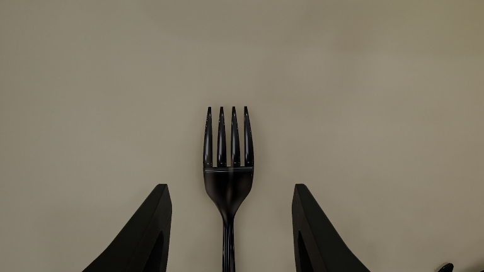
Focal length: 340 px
How much distance separates the camera from the black fork (millimetres)? Tell me briefly.
Around 161 millimeters.
Say whether the arm needs to shift left or right to align with the point at (208, 163). Tell me briefly.
Going by the photo, left.
What's the left-right separation from the fingertips to the point at (210, 130) (millimetres)? Tell me briefly.
Looks like 10 millimeters left.
Measured only along the gripper's pointing direction, how far away from the fingertips is the point at (227, 238) (millimetres)? Tell me briefly.
21 millimeters or so.
What distance along the pointing axis separates the jaws from the point at (210, 130) (millimetres)? Tell me briefly.
39 millimeters more.
